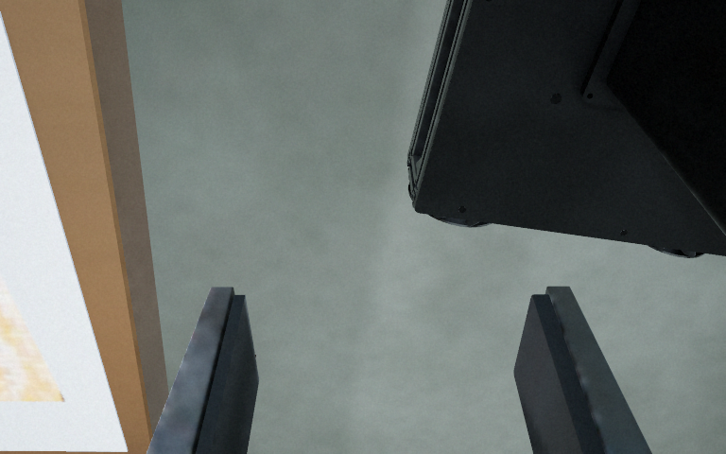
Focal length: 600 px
Q: How much distance separates the camera from the spot at (x=4, y=234)?
A: The z-distance from the camera to the spot at (x=4, y=234) is 167 mm.
Q: How much distance separates the camera from the spot at (x=543, y=321)?
A: The z-distance from the camera to the spot at (x=543, y=321) is 104 mm.
Q: How much distance separates the camera from the spot at (x=460, y=109)?
A: The z-distance from the camera to the spot at (x=460, y=109) is 675 mm.
Q: How much distance separates the camera from the spot at (x=428, y=172)?
A: The z-distance from the camera to the spot at (x=428, y=172) is 725 mm.
Q: How much distance separates the camera from the spot at (x=710, y=212)?
A: The z-distance from the camera to the spot at (x=710, y=212) is 455 mm.
Q: How much distance separates the camera from the spot at (x=13, y=210)?
A: The z-distance from the camera to the spot at (x=13, y=210) is 162 mm.
Q: Tell me the distance from the camera to the spot at (x=685, y=51).
A: From the viewpoint of this photo, the spot at (x=685, y=51) is 509 mm away.
Q: I'd like to know the distance between the spot at (x=685, y=51) and the spot at (x=460, y=109).
A: The direct distance between the spot at (x=685, y=51) and the spot at (x=460, y=109) works out to 233 mm.
